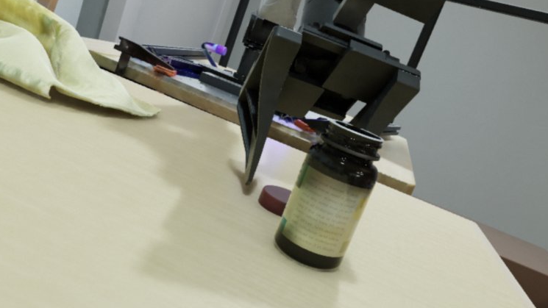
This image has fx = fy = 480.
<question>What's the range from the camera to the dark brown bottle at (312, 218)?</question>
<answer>Depth: 28.5 cm.</answer>
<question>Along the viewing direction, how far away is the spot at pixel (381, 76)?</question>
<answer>It's about 36.1 cm away.</answer>
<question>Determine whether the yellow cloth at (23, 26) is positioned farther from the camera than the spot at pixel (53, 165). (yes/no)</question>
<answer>yes</answer>
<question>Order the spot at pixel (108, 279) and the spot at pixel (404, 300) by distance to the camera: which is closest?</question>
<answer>The spot at pixel (108, 279).</answer>
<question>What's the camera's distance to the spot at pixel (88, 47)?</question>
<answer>83.9 cm.</answer>
